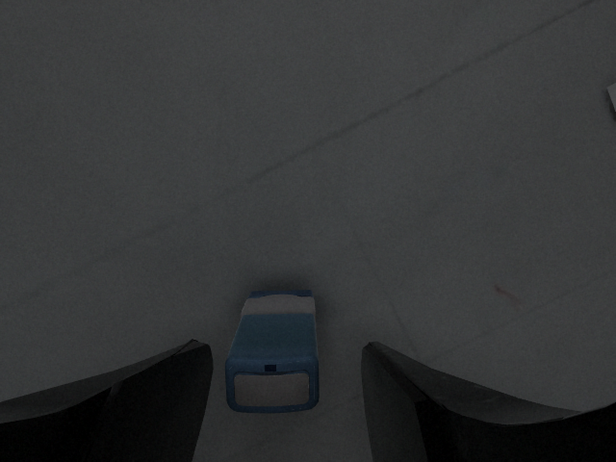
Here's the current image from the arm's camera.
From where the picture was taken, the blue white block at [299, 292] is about 0.144 m away.
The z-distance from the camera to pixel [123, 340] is 0.150 m.
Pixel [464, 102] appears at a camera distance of 0.140 m.
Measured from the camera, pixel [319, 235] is 0.146 m away.
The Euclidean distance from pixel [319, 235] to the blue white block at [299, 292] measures 0.022 m.
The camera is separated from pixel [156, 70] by 0.137 m.
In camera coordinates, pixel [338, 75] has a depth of 0.138 m.
